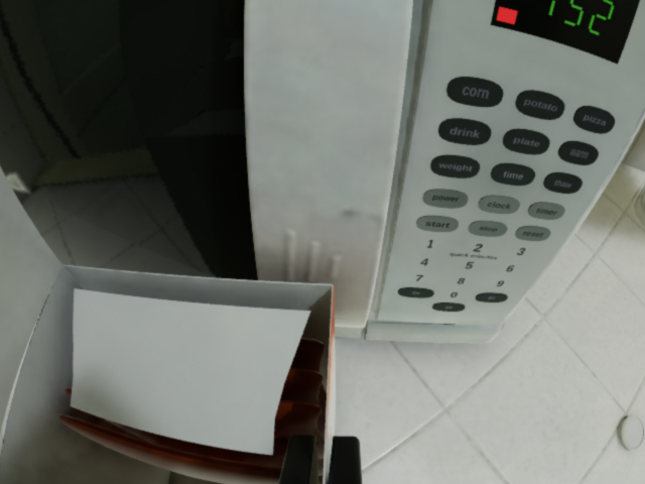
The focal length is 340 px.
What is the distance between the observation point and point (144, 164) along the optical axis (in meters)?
0.106

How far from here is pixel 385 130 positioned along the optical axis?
0.203ft

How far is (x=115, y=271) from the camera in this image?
9.4cm

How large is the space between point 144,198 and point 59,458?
105 millimetres

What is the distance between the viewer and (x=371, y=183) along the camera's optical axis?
0.231 feet

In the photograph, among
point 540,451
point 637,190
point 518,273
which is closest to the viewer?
point 518,273

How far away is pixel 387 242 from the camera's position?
0.412 feet

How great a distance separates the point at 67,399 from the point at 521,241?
0.588 feet

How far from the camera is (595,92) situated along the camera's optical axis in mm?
62

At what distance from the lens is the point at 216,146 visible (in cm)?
9.8

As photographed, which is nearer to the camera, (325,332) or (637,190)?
(325,332)

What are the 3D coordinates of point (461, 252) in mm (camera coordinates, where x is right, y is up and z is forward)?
(53, -4, 121)

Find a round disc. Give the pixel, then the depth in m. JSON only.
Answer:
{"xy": [635, 433], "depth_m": 0.141}

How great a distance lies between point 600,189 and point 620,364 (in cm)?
20.4

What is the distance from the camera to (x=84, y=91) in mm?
82

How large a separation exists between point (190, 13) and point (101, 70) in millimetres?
36

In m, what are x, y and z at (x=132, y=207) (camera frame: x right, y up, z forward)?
(-0.079, 0.014, 0.125)

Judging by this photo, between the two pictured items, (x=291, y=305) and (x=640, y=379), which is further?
(x=640, y=379)
